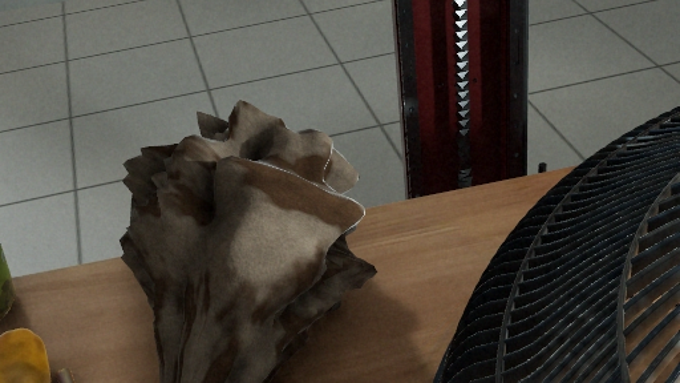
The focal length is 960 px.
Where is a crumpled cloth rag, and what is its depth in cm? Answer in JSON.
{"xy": [271, 258], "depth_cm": 42.4}
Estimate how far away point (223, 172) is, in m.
0.43
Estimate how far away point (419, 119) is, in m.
1.10
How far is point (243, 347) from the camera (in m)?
0.42
